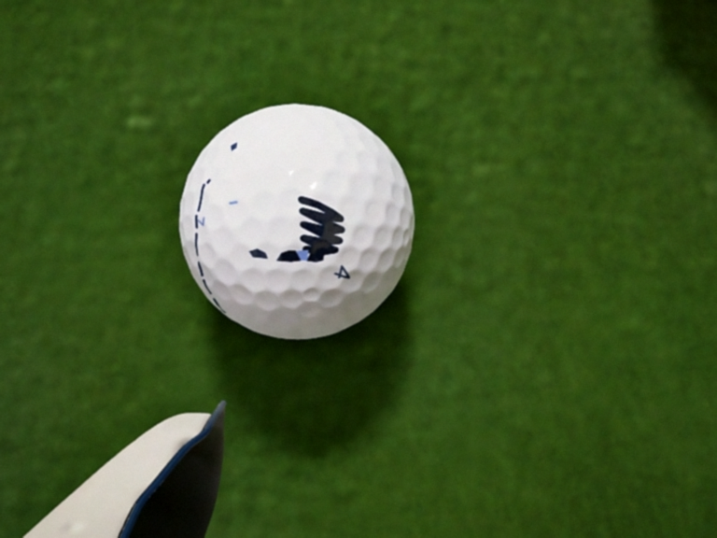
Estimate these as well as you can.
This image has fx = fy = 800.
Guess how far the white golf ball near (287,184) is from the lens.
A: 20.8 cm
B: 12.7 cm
B
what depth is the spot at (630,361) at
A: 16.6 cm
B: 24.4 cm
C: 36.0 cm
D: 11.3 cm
A
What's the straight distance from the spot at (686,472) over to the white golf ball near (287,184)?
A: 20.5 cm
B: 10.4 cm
B
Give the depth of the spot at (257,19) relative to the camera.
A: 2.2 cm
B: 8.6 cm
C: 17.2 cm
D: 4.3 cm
C
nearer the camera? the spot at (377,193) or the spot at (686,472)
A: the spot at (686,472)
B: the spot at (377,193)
B
